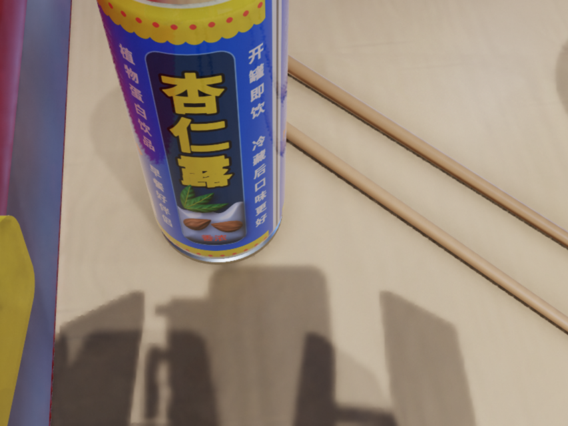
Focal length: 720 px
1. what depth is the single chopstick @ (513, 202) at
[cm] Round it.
The depth is 29 centimeters.
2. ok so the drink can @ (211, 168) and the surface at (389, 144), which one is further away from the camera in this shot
My answer is the surface at (389, 144).
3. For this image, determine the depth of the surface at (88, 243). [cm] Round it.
Depth: 28 centimeters.
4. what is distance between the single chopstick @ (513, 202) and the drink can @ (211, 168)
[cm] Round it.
It comes to 13 centimeters.
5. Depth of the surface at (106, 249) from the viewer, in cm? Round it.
It's about 28 centimeters away.
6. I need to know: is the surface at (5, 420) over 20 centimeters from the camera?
No
